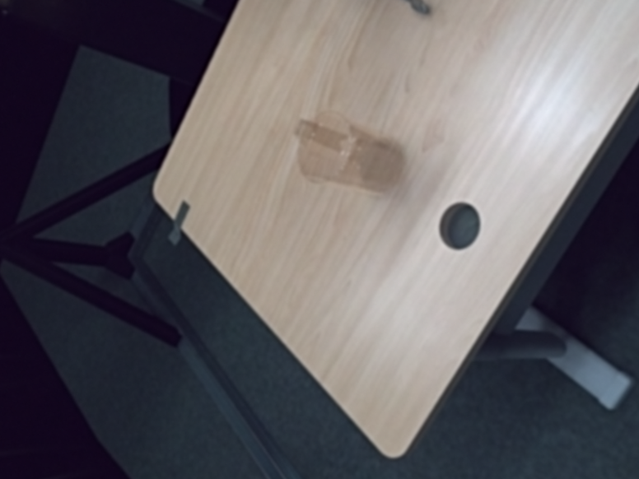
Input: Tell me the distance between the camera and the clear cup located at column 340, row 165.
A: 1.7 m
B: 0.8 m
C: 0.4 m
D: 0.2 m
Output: B: 0.8 m
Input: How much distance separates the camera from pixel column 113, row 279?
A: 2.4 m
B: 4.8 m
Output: A: 2.4 m
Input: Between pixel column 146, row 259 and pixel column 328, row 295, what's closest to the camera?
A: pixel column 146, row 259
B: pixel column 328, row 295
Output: B: pixel column 328, row 295
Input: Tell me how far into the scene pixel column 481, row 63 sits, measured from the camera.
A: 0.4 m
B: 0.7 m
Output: B: 0.7 m
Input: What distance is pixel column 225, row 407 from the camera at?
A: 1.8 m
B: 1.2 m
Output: A: 1.8 m
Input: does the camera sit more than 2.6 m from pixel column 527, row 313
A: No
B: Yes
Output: A: No
